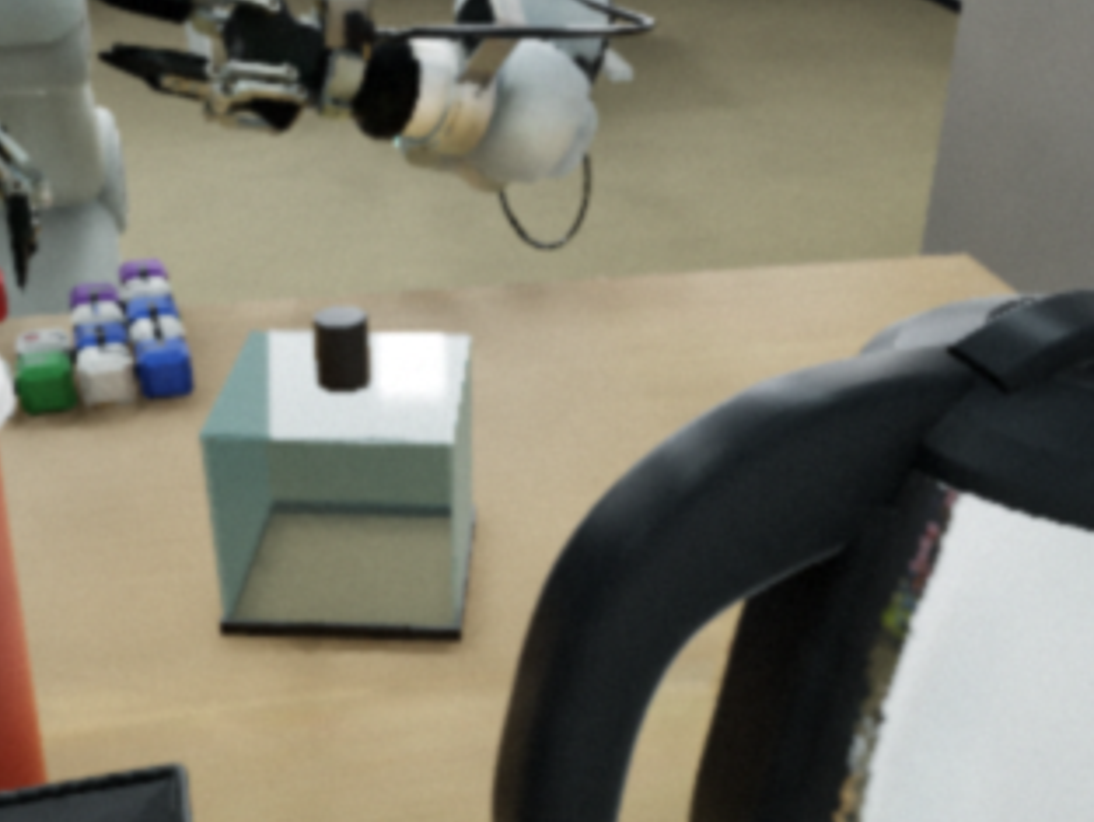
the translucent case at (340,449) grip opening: 114 mm
